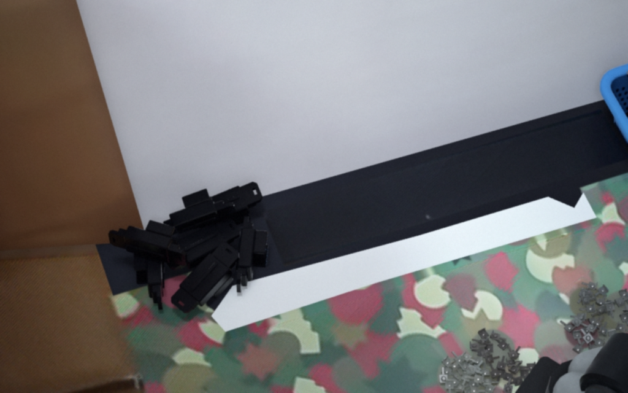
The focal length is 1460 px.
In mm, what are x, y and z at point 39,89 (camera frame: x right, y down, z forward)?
(-239, -93, 1273)

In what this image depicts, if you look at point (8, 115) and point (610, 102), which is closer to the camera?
point (8, 115)

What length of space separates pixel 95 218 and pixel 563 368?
0.489 metres

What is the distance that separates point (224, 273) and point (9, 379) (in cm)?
22.5

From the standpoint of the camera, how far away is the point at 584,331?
4.616ft

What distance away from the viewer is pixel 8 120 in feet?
4.268

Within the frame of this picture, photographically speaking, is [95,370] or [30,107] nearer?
[30,107]

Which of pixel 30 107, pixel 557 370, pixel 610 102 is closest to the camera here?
pixel 557 370

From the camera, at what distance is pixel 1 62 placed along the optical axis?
4.077 ft

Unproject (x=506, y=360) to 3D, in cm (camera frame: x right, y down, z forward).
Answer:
(18.3, 15.5, 138.4)

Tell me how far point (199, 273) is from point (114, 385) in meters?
0.134

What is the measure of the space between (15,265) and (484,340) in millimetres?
465

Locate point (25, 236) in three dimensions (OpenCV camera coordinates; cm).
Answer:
(-28.4, 3.9, 143.6)

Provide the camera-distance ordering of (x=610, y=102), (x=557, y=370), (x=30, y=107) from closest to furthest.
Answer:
(x=557, y=370)
(x=30, y=107)
(x=610, y=102)

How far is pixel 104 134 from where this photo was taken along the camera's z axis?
132.7cm

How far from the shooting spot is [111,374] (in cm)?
137.6

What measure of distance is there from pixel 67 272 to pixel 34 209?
76mm

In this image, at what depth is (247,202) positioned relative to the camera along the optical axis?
145.1 cm

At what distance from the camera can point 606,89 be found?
1.493 m

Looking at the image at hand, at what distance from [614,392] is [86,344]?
0.529 metres

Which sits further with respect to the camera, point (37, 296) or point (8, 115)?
point (37, 296)

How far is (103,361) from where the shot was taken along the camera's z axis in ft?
4.541

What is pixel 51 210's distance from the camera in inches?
55.45
